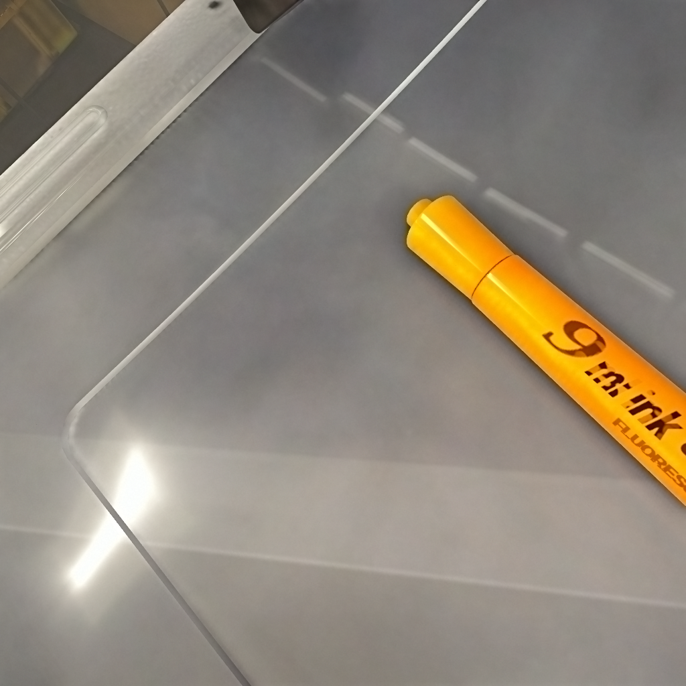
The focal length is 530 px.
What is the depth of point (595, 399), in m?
0.12
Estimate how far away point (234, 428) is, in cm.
14.9
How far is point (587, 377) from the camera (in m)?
0.12
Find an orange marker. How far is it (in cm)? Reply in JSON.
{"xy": [624, 384], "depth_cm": 11.6}
